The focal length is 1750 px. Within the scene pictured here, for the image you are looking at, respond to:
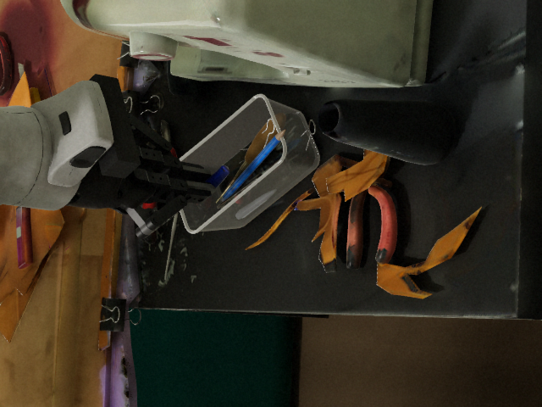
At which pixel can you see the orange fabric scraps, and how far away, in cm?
[329, 245], 159.6 cm

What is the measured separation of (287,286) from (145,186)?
0.559ft

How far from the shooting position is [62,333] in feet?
6.171

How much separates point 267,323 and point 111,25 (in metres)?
1.258

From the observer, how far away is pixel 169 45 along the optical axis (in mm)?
1483

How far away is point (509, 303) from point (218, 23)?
0.338 meters

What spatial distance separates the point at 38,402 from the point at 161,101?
36.0cm

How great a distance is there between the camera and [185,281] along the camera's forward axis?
5.816ft

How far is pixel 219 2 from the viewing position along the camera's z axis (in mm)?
1397

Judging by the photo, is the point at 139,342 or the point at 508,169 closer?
the point at 508,169

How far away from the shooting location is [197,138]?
1.777 m

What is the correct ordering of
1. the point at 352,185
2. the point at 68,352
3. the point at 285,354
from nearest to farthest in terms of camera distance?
1. the point at 352,185
2. the point at 68,352
3. the point at 285,354

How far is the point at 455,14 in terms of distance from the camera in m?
1.534

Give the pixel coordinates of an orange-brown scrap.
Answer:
[363,170]

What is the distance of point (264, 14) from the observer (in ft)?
4.626

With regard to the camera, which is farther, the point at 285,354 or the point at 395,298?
the point at 285,354

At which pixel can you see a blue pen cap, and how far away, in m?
(215, 180), 1.667 m

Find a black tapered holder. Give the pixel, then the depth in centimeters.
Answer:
(417, 119), 149.0 centimeters

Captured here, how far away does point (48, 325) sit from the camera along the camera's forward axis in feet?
6.235

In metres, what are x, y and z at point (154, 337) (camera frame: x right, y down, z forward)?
(-0.170, 0.196, 2.552)

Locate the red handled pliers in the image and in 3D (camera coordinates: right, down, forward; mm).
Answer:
(390, 231), at (106, 25, 1545)

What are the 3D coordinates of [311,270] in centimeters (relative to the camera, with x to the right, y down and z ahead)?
(3.8, 6.3, 164.0)

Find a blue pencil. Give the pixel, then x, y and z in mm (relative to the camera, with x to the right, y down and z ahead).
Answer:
(232,187), at (-37, -15, 1692)
